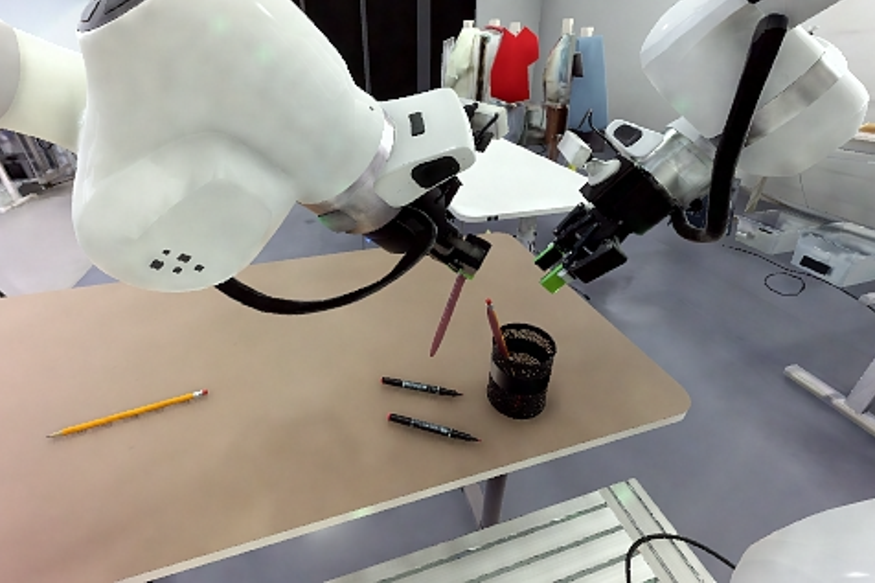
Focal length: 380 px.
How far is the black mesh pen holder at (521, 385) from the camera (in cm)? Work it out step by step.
Physical size ≈ 12.7 cm
Edges: (516, 419), (527, 323)
Apparent size = √((527 − 516)² + (419 − 323)²) = 97 px
Distance from the camera = focal length × physical size ÷ apparent size = 380 × 12.7 ÷ 97 = 49.8 cm
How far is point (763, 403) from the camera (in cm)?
162.3
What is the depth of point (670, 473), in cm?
135.9
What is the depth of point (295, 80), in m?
0.187
